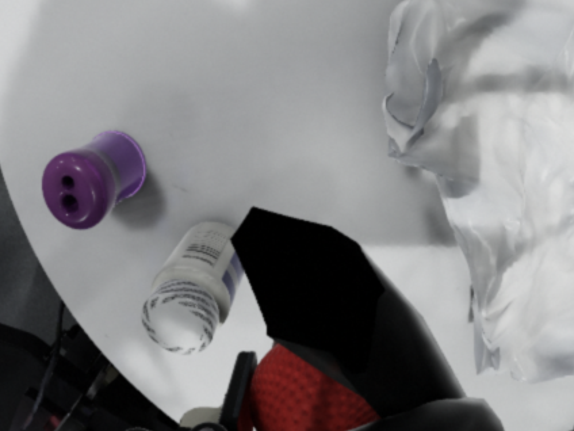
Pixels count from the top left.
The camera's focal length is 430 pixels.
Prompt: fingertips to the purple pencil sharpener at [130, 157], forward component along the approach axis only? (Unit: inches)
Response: It's 4.6 in.

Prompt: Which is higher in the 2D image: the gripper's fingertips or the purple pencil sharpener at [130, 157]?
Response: In the 2D image, the purple pencil sharpener at [130, 157] appears higher than the gripper's fingertips.

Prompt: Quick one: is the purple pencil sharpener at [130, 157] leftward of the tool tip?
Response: yes

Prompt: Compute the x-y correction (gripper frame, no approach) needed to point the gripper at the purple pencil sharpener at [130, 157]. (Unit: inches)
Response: Go 4.6 in to the left and 2.2 in up.

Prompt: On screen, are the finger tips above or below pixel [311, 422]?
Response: The finger tips appear above pixel [311, 422] in the picture.

